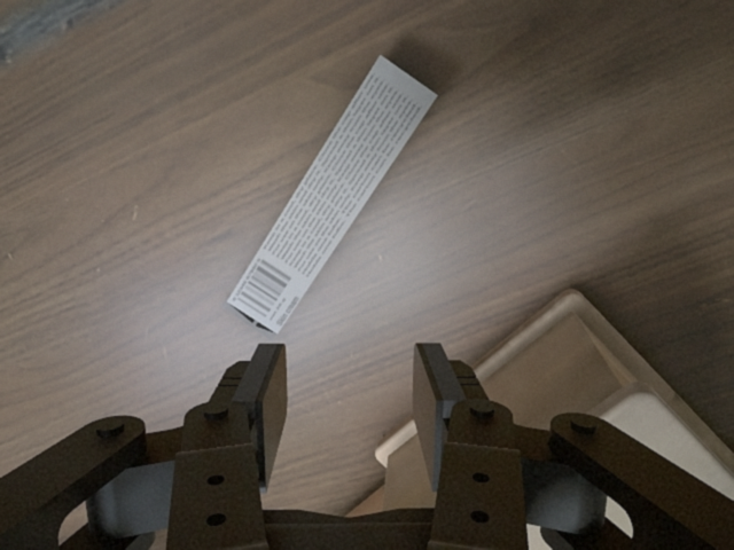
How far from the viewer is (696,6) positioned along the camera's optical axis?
0.261m

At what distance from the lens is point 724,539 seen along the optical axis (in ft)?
0.262

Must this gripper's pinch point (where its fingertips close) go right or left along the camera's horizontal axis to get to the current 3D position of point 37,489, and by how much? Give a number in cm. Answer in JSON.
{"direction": "left", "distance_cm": 4.7}

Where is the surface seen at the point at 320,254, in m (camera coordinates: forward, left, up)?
(0.285, 0.023, 0.010)

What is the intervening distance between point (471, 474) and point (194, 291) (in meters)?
0.269

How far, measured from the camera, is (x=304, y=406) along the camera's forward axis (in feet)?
1.129

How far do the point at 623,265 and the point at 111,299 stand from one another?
28.4 cm

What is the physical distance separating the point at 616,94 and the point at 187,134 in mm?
214

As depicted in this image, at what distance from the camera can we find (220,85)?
0.958ft

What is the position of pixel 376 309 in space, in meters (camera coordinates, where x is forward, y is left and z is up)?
(0.321, -0.005, -0.019)

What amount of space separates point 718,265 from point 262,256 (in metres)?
0.232

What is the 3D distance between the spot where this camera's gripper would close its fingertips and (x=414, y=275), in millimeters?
164

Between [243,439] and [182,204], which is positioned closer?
[243,439]

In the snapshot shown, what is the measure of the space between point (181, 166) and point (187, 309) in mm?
82

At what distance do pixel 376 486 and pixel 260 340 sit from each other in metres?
0.116

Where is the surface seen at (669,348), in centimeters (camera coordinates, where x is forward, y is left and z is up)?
(31.1, -16.2, -4.0)

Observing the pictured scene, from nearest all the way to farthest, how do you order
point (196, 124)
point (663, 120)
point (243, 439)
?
point (243, 439) → point (663, 120) → point (196, 124)

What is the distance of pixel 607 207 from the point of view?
0.291m

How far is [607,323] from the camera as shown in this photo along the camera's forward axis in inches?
11.82

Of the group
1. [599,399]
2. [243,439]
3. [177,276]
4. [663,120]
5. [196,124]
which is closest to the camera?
[243,439]

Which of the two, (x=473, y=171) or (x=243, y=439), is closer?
(x=243, y=439)

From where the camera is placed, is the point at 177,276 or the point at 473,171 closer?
the point at 473,171

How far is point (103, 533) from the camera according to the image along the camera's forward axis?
106 mm

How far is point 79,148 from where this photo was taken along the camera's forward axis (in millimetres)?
310

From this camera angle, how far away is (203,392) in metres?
0.348

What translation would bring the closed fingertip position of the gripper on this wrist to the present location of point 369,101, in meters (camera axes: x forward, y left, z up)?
(0.106, -0.006, 0.108)

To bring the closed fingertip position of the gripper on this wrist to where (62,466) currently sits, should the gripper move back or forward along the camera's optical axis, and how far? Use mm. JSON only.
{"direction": "back", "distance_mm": 59}
